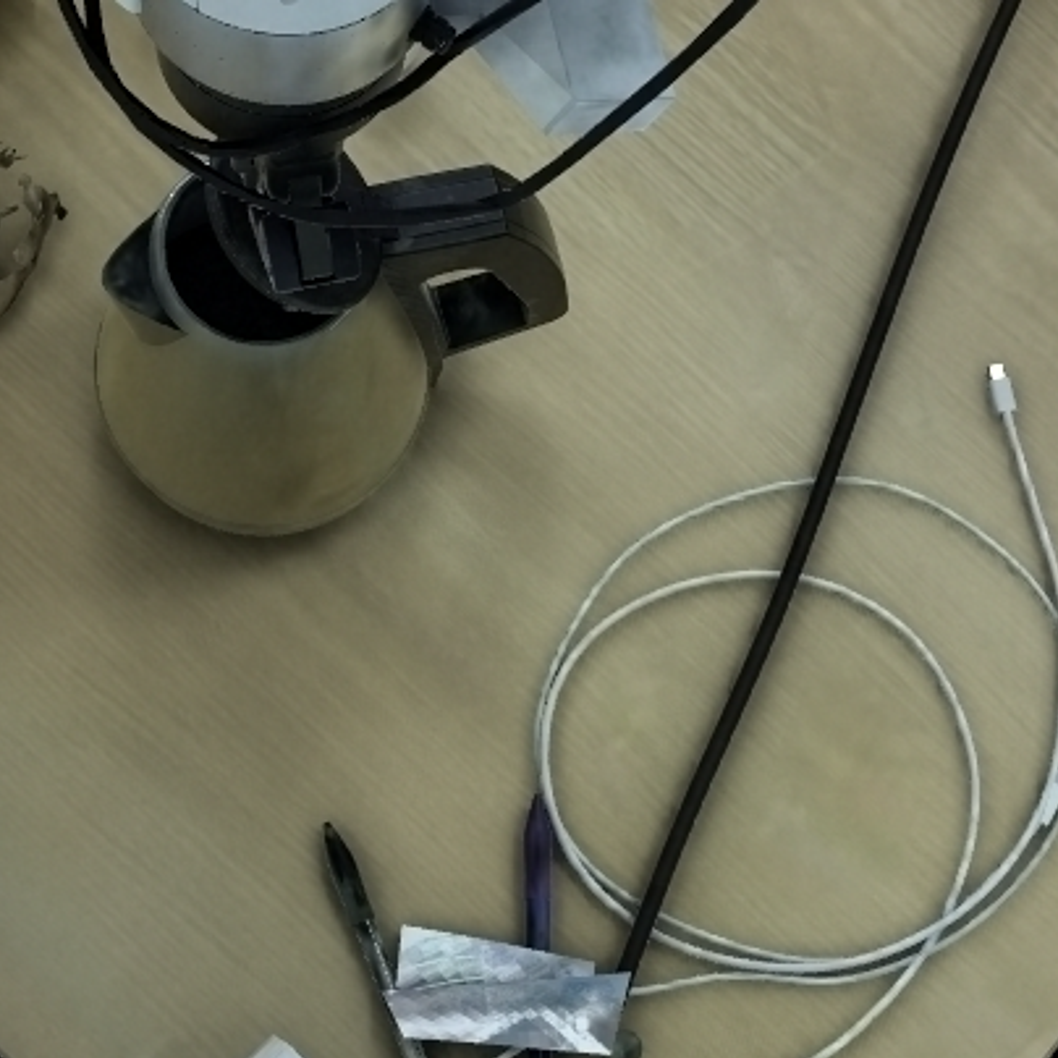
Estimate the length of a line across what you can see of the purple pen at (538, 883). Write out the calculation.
Physical size ≈ 6.6 cm
Edges: (538, 794), (538, 950)
Size in the image = 950 − 794 = 156 px
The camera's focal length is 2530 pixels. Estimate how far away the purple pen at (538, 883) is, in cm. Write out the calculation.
Depth = focal length × physical size ÷ size in the image = 2530 × 6.6 ÷ 156 = 107.0 cm
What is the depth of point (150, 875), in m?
1.05
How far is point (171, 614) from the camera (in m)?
1.07
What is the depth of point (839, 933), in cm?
108.1
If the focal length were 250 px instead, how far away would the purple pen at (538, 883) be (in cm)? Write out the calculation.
Depth = focal length × physical size ÷ size in the image = 250 × 6.6 ÷ 156 = 10.6 cm
